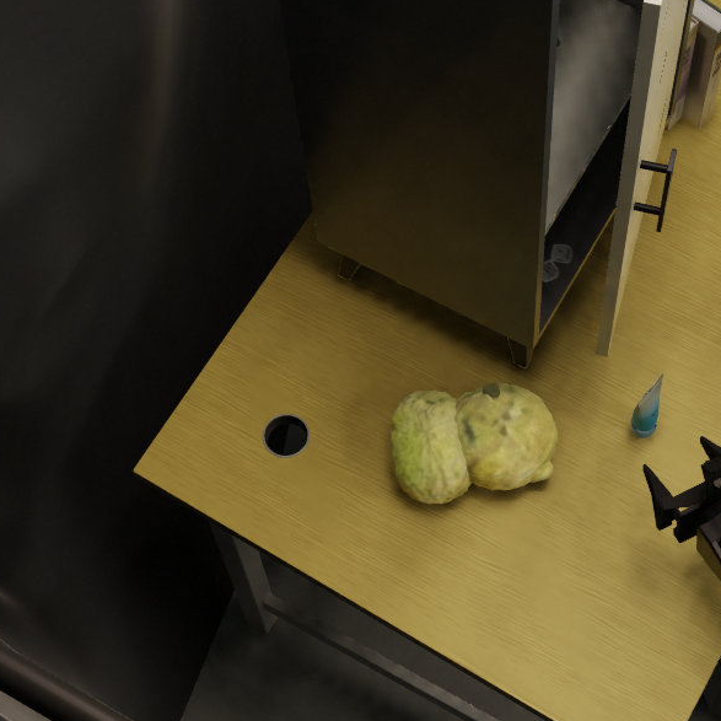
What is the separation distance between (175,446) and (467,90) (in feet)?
2.596

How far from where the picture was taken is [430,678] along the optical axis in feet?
10.668

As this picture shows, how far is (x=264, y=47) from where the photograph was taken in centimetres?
325.9

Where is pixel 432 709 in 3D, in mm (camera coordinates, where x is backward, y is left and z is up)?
(-3230, -118, -571)

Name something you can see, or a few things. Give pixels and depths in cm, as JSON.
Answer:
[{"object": "grey cabinet", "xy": [453, 23], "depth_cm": 195.1}]

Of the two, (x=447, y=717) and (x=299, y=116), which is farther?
(x=447, y=717)

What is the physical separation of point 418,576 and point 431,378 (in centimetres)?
27.7

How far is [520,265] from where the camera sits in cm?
234.2

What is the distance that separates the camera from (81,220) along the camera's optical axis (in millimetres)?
2555

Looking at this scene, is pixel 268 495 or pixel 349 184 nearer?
pixel 349 184

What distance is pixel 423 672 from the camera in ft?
10.684

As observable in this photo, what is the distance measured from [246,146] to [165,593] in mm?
750

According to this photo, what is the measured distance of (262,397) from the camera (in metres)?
2.660

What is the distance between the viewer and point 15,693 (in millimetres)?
1164

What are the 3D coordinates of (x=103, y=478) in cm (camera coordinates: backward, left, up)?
(-288.7, 37.2, -17.1)

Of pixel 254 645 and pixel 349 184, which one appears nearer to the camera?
pixel 349 184

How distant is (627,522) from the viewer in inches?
100.82

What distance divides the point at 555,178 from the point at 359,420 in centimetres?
45.6
